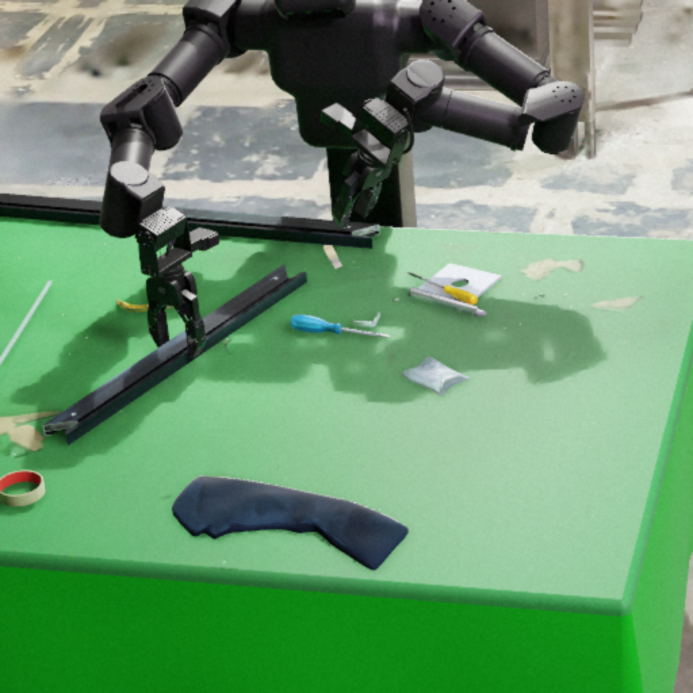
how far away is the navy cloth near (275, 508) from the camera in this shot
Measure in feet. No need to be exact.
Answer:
13
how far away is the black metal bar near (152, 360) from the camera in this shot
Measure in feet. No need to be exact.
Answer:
14
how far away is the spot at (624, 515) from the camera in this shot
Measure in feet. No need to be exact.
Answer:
13
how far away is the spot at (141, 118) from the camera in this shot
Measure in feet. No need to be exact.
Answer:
15
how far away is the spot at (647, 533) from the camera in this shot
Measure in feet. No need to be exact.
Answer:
13
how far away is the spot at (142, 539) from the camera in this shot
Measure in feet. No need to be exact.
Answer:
13
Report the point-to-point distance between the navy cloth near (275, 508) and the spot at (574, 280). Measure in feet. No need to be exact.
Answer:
3
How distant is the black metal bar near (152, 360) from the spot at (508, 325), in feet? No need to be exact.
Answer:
2
